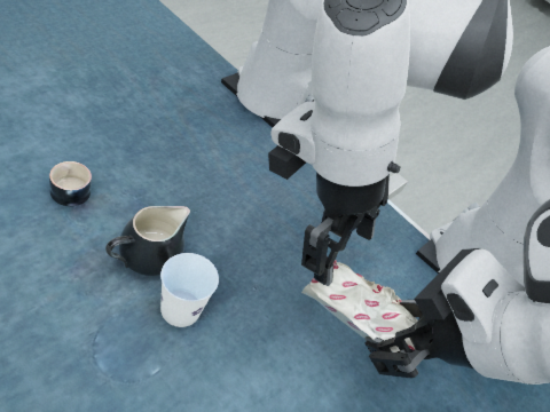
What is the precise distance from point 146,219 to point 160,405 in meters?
0.264

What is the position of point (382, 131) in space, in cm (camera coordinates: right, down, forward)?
(10.0, -7.0, 53.3)

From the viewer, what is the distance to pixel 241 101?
109.7cm

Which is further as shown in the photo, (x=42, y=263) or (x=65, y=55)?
(x=65, y=55)

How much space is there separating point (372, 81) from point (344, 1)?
70 mm

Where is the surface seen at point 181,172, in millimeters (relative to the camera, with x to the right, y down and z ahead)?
(-153, -56, 944)

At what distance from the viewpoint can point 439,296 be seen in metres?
0.565

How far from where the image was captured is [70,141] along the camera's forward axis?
0.925 metres

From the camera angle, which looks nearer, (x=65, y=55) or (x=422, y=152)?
(x=65, y=55)

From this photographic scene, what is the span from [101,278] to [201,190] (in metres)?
0.227

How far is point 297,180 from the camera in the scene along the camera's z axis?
1004mm

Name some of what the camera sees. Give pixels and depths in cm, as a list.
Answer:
- white paper cup (183,303): 70.5 cm
- small black cup (65,179): 86.4 cm
- black pitcher (139,242): 75.5 cm

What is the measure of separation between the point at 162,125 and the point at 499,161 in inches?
75.41

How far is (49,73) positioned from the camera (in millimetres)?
1017

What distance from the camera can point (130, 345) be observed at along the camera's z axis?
72.6 centimetres

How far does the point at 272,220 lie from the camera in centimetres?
92.7

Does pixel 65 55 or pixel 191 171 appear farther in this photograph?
pixel 65 55

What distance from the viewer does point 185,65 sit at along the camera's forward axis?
113.5cm
